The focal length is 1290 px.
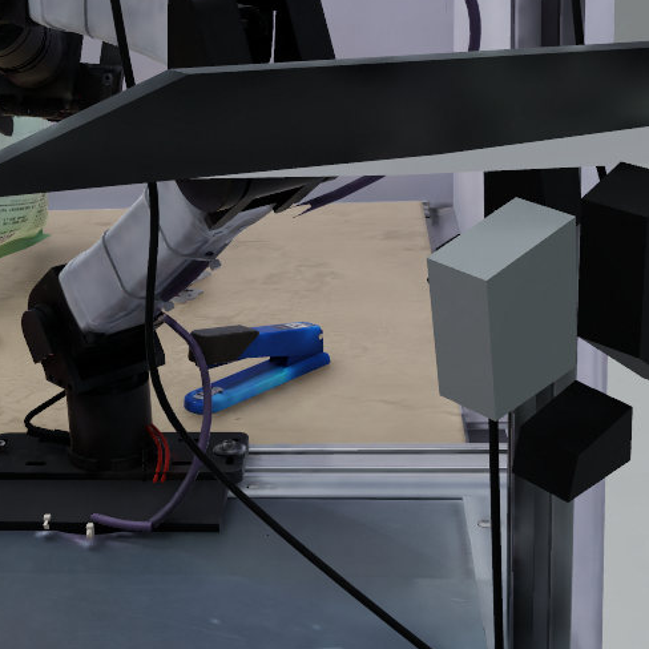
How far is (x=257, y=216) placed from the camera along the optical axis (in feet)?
2.60

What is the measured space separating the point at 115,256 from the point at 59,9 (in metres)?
0.17

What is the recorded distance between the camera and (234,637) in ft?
2.52

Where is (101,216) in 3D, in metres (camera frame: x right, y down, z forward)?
(-0.288, -0.140, 1.655)

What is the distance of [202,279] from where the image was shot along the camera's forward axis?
4.604ft

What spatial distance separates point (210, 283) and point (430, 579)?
628mm

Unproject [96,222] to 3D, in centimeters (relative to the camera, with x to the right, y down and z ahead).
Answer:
(-29.0, -12.9, 162.6)

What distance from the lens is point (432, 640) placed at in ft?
2.51

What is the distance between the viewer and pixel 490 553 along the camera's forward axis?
852 millimetres

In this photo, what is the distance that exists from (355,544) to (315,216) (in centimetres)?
80.8

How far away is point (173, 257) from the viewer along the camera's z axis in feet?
2.66

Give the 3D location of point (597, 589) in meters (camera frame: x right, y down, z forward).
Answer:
(0.144, 0.140, 0.719)

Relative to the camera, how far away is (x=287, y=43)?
0.76 m

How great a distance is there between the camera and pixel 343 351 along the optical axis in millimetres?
1201

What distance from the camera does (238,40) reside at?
0.70 metres
